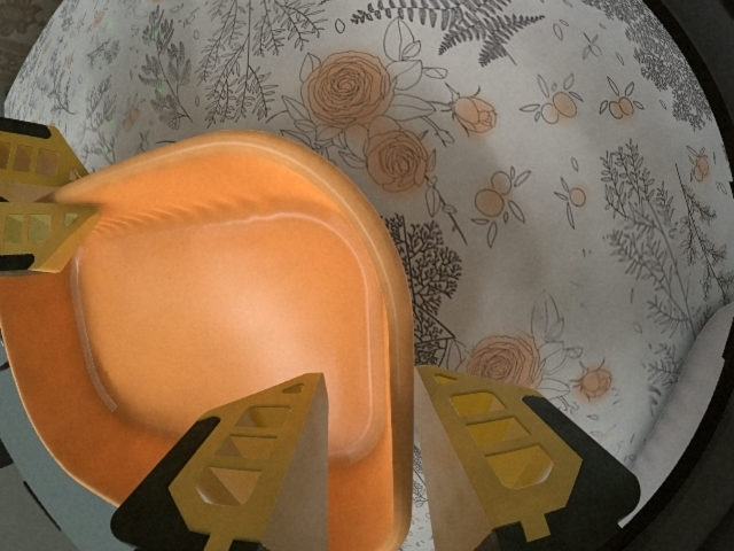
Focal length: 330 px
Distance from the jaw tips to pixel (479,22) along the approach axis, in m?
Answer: Something like 0.087m.
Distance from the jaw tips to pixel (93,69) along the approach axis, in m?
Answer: Something like 0.150m.
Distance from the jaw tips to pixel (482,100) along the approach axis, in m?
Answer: Something like 0.073m.
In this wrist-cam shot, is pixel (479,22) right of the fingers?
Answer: Yes.
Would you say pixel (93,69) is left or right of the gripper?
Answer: Left, that's it.
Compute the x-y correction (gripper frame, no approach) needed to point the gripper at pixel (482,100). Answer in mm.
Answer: To line the gripper up with pixel (482,100) in its own frame, it should move 52mm to the right and 82mm up.
